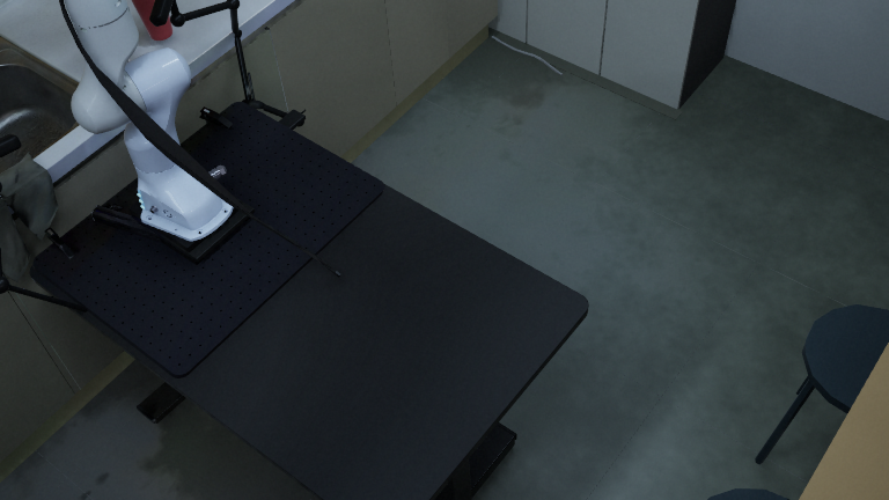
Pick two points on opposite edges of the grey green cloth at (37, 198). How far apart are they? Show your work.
True size ~ 15.1 cm
Edge pixels: (10, 167), (53, 217)
Size in the image = sqrt((53 - 10)**2 + (217 - 167)**2) = 66 px
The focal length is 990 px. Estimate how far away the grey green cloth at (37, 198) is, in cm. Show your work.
Distance from the camera = focal length * true size / size in the image = 990 * 15.1 / 66 = 226.5 cm
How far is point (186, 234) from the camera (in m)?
2.228
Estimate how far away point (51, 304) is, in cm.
252.5
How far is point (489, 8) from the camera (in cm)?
366.9
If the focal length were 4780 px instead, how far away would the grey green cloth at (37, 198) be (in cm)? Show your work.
Distance from the camera = focal length * true size / size in the image = 4780 * 15.1 / 66 = 1093.6 cm
